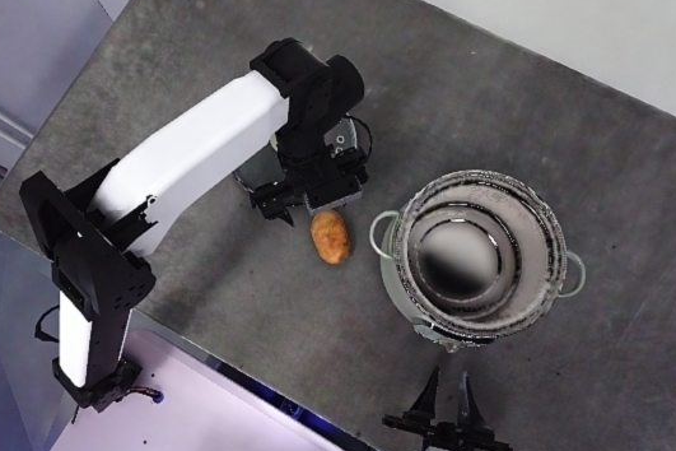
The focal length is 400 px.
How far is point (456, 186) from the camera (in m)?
0.58
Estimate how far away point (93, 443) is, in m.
0.64
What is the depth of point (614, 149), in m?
0.72
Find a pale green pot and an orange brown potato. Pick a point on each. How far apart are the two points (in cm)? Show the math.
Pale green pot: pixel (455, 292), depth ≈ 62.9 cm
Orange brown potato: pixel (325, 235), depth ≈ 63.7 cm
Offset in the image plane ≈ 22.5 cm
Depth offset = 63.7 − 62.9 = 0.8 cm
Straight-line distance = √(offset in the image plane² + depth offset²) = √(22.5² + 0.8²) = 22.5 cm
